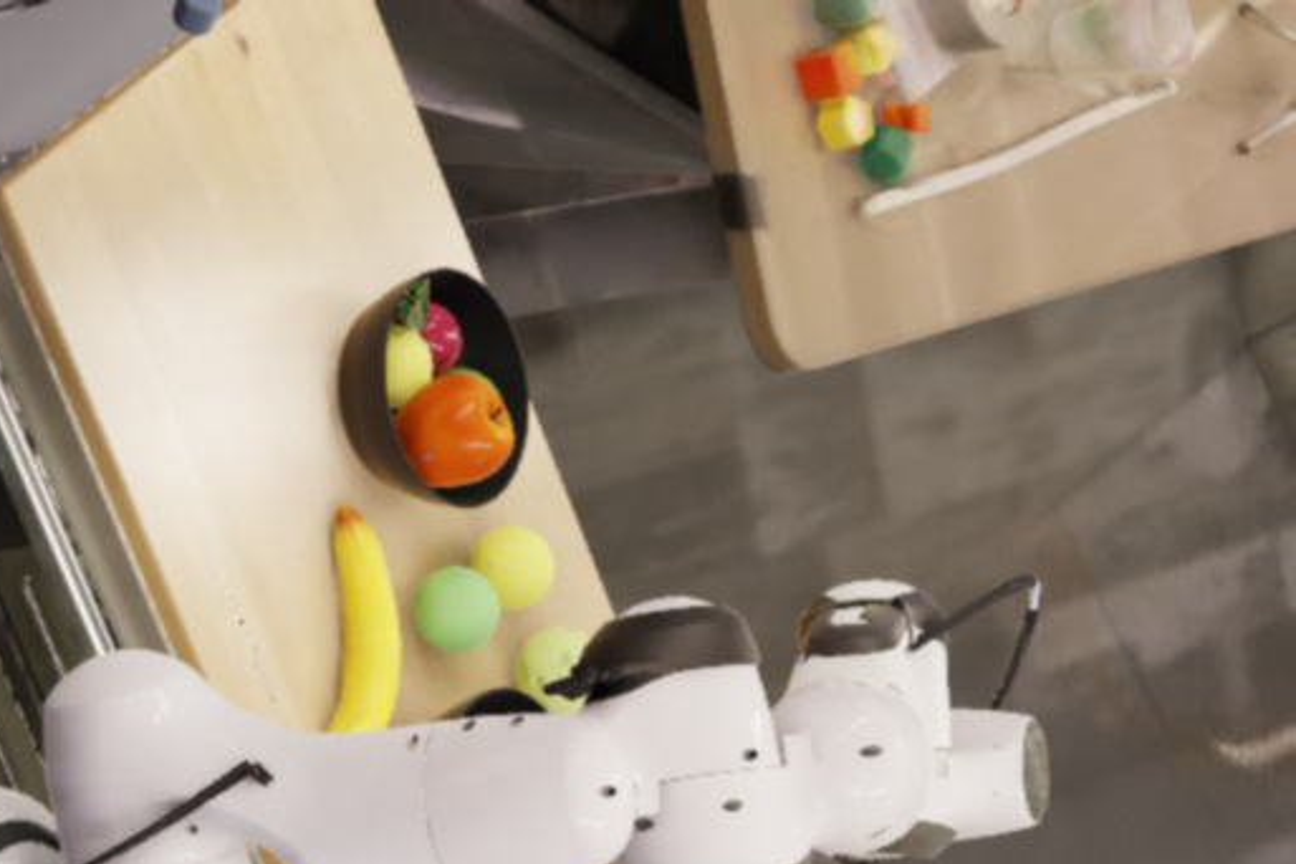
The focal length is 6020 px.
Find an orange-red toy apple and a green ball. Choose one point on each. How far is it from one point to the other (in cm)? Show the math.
Orange-red toy apple: at (456, 435), depth ≈ 415.4 cm
Green ball: at (456, 602), depth ≈ 421.9 cm
Difference in the image plane ≈ 11.7 cm
Depth difference = 421.9 - 415.4 = 6.5 cm
Straight-line distance = √(difference in the image plane² + depth difference²) = √(11.7² + 6.5²) = 13.4 cm
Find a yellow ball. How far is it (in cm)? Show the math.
Pixel: (506, 552)
Edge pixels: (490, 530), (541, 598)
Apparent span = √((541 - 490)² + (598 - 530)²) = 85 px
Real span ≈ 6.0 cm
Distance = focal length · real span / apparent span = 6020 · 6.0 / 85 = 424.9 cm
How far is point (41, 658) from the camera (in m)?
4.105
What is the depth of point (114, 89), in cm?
408.1
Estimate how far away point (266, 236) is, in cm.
416.9
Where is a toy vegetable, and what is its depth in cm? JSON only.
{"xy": [413, 301], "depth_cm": 416.7}
